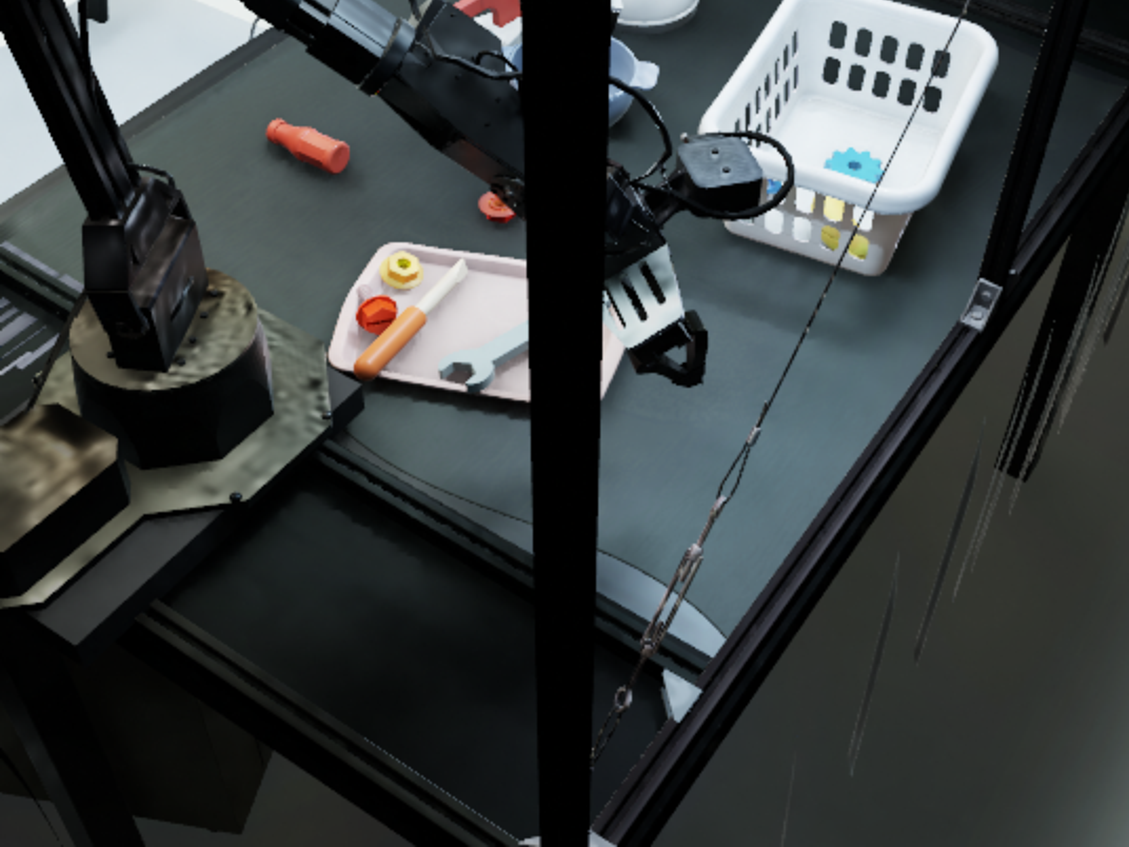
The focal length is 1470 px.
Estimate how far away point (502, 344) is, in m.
1.148
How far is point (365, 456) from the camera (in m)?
1.087
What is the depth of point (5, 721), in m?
1.533
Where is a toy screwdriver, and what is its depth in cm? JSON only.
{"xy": [411, 317], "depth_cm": 115.2}
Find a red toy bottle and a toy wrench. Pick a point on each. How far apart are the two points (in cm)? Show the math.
Red toy bottle: pixel (306, 142), depth ~ 129.6 cm
Toy wrench: pixel (483, 357), depth ~ 113.6 cm
Offset in the image plane ~ 25.7 cm
Depth offset = 129.6 - 113.6 = 16.0 cm
Total distance = sqrt(offset in the image plane**2 + depth offset**2) = sqrt(25.7**2 + 16.0**2) = 30.3 cm
